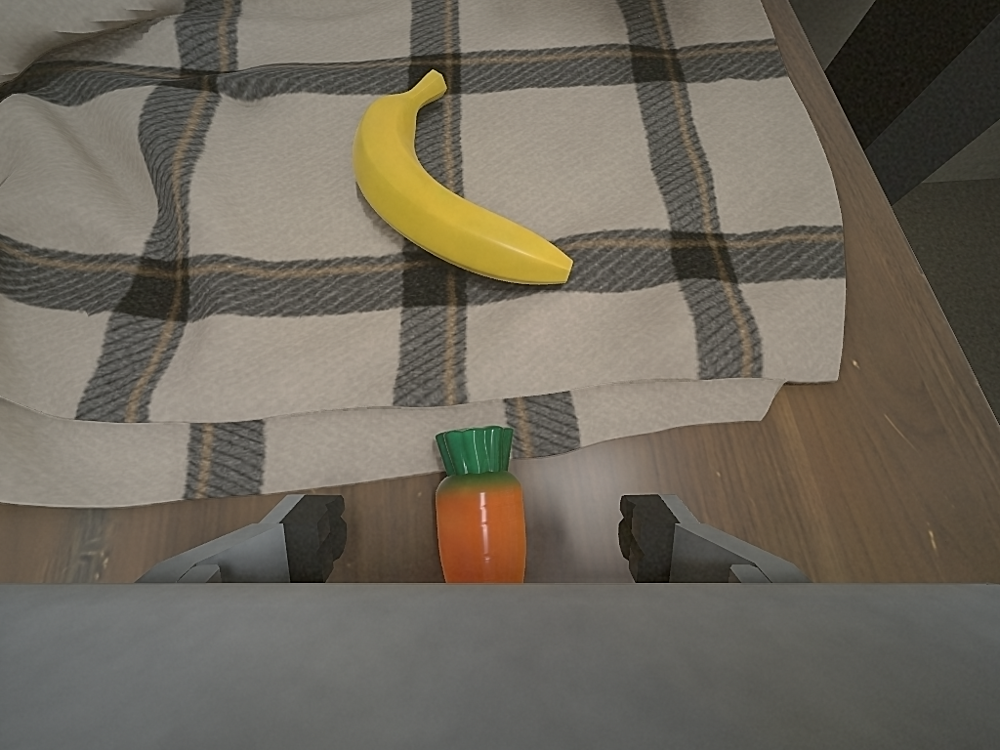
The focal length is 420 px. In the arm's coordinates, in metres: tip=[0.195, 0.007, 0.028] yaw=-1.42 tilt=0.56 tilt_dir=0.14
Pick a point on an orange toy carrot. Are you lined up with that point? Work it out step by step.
Orange toy carrot: pixel (475, 465)
Going straight down, the gripper lands at: (486, 516)
Error right in the image ≈ -0.005 m
Error up in the image ≈ 0.021 m
Image right, in the arm's axes = (cos(yaw), sin(yaw)) = (cos(-1.42), sin(-1.42)) = (0.150, -0.989)
Image up, in the arm's axes = (-sin(yaw), cos(yaw)) = (0.989, 0.150)
Move = error right × image right + error up × image up = -0.005 × (0.150, -0.989) + 0.021 × (0.989, 0.150) = (0.020, 0.008) m
Target = tip + move = (0.195, 0.007) + (0.020, 0.008) = (0.215, 0.015) m
Distance to move = √(0.020² + 0.008²) = 0.022 m
Lined up (within 0.02 m)? 0.022 ≥ 0.02, so no
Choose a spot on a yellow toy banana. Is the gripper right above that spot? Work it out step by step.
Yellow toy banana: pixel (510, 258)
Going straight down, the gripper lands at: (486, 516)
Error right in the image ≈ 0.011 m
Error up in the image ≈ 0.126 m
Image right, in the arm's axes = (cos(yaw), sin(yaw)) = (cos(-1.42), sin(-1.42)) = (0.150, -0.989)
Image up, in the arm's axes = (-sin(yaw), cos(yaw)) = (0.989, 0.150)
Move = error right × image right + error up × image up = 0.011 × (0.150, -0.989) + 0.126 × (0.989, 0.150) = (0.126, 0.008) m
Target = tip + move = (0.195, 0.007) + (0.126, 0.008) = (0.321, 0.015) m
Distance to move = √(0.126² + 0.008²) = 0.126 m
Lined up (within 0.02 m)? 0.126 ≥ 0.02, so no
